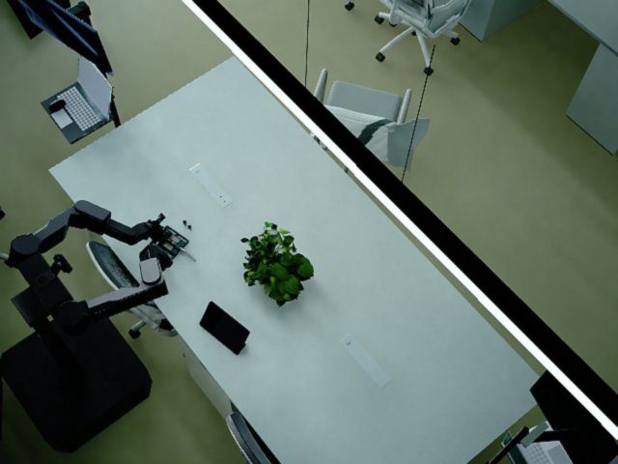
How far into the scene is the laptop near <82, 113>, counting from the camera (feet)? 14.2 ft.
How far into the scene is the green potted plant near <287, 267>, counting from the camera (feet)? 12.6 ft.
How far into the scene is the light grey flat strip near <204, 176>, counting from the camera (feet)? 14.1 ft.
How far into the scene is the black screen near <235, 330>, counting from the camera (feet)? 12.5 ft.
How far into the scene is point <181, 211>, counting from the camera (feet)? 13.8 ft.
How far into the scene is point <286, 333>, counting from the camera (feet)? 12.8 ft.
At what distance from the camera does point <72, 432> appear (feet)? The camera is 13.6 ft from point <72, 432>.
